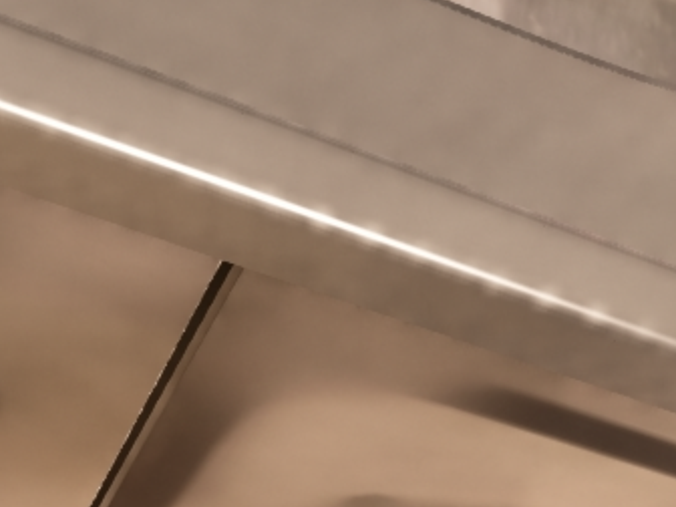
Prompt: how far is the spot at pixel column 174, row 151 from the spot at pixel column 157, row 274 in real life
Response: 7.3 centimetres

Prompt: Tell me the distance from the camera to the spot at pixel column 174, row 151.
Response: 36.0 centimetres

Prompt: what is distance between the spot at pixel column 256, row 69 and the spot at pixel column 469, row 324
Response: 9.3 centimetres

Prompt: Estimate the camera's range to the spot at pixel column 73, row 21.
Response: 39.3 centimetres

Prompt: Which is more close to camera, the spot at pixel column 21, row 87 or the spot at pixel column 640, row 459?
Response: the spot at pixel column 21, row 87

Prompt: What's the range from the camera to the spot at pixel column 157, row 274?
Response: 42.5 centimetres

